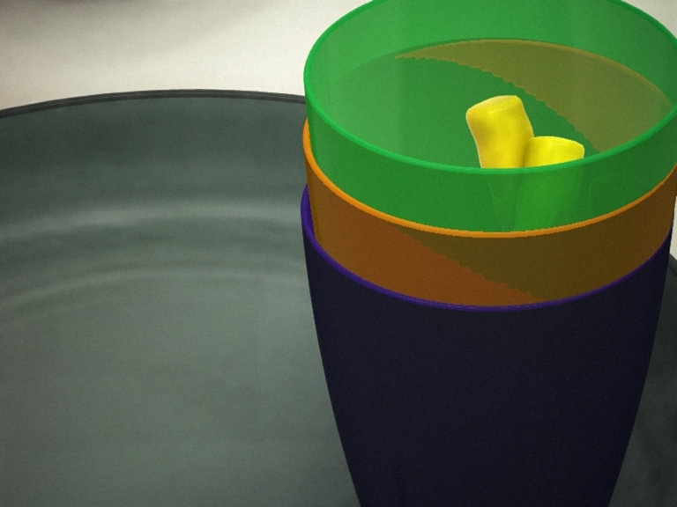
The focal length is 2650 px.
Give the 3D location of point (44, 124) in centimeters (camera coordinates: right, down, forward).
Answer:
(-7.6, -3.3, 68.2)

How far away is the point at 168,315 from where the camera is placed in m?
0.66

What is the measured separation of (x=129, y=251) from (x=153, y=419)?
0.07m

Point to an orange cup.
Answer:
(606, 241)

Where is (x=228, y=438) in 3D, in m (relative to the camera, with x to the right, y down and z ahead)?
(-0.026, 0.043, 0.620)

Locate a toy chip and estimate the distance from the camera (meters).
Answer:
[496, 129], 0.565 meters

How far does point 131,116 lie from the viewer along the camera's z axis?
687 millimetres

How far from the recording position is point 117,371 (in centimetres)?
64.1

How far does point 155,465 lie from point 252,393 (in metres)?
0.04

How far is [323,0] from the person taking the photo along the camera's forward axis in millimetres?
806

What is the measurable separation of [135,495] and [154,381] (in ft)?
0.14

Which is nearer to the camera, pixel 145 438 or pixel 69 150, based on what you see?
pixel 145 438

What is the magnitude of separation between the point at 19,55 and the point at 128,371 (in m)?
0.17

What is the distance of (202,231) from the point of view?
68.7 cm

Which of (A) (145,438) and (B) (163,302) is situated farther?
(B) (163,302)

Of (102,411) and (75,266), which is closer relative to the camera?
(102,411)

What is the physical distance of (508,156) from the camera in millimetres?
566

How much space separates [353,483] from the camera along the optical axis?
607mm

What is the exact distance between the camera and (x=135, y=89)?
2.502 feet
